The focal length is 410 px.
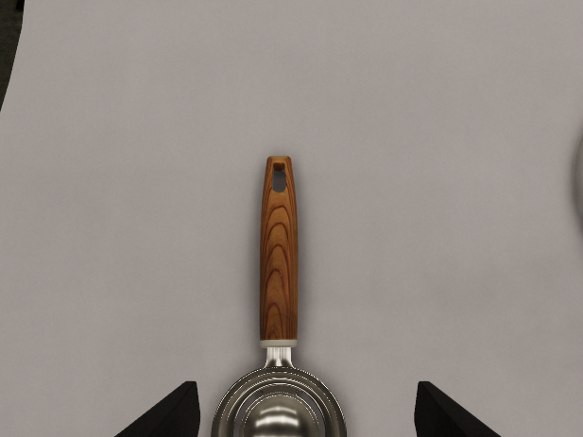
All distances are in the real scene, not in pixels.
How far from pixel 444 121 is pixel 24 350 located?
31.0cm

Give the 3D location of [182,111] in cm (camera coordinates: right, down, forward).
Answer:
(-7.6, -7.5, 29.9)

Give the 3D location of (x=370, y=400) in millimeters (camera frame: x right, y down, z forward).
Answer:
(47, 107, 237)

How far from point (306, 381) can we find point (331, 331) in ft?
0.112

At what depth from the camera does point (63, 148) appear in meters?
0.291

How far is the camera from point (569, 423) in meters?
0.230

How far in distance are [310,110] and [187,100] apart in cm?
8.8

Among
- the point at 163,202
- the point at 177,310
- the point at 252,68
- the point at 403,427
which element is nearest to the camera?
the point at 403,427

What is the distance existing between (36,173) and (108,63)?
0.094 metres

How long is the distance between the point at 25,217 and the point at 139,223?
2.92 inches

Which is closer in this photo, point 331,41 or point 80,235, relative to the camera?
point 80,235

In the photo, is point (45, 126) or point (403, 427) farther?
point (45, 126)

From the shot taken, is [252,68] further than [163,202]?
Yes

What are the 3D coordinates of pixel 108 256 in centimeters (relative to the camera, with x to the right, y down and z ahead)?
(-11.6, 2.4, 26.7)

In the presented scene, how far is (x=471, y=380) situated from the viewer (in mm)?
239

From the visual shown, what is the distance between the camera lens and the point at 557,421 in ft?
0.758

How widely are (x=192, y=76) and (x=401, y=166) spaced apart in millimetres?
163

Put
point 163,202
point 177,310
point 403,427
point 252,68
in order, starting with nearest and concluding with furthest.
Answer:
1. point 403,427
2. point 177,310
3. point 163,202
4. point 252,68

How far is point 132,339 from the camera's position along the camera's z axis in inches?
9.85

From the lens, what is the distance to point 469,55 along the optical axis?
312mm

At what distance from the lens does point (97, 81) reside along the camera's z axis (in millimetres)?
308

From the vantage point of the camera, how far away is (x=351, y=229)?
27.0 cm

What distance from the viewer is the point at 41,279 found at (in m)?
0.263
